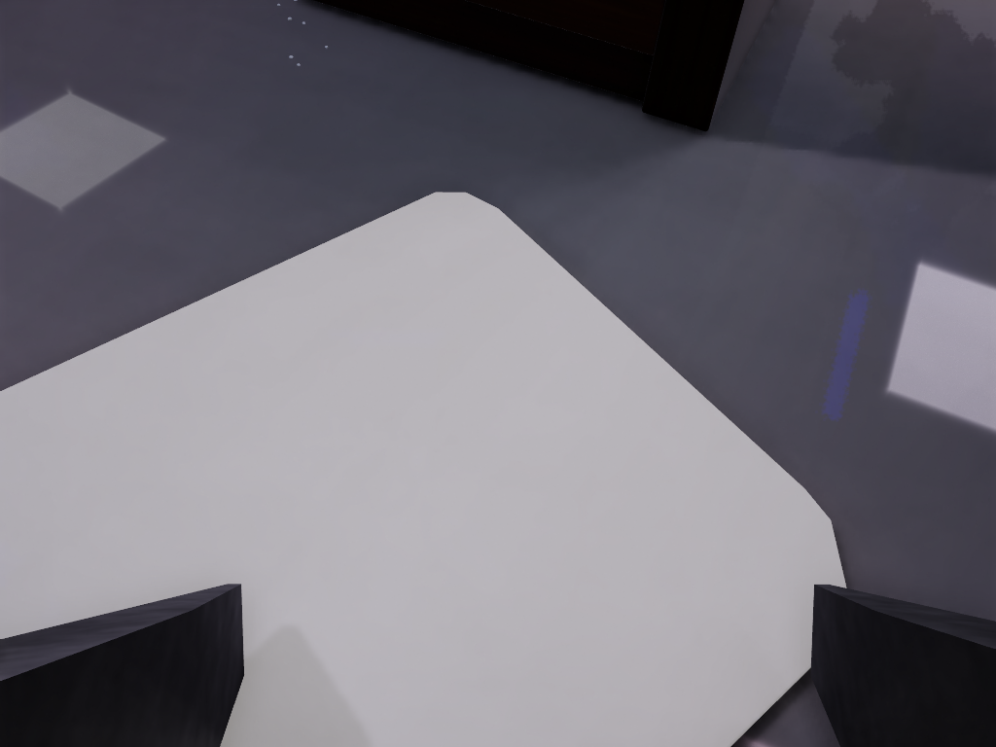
offset to the spot at pixel x=887, y=499, gripper frame (m): right by 0.048, up by 0.010, forward by 0.025
finger alignment to the spot at pixel x=679, y=492 (m): right by 0.020, up by 0.012
the spot at pixel x=895, y=575 up/down offset (gripper frame) (m): up by 0.002
tool tip to the spot at pixel x=679, y=492 along axis (m): 0.021
L/R offset from the jaws to the spot at pixel x=895, y=575 (m): right by 0.046
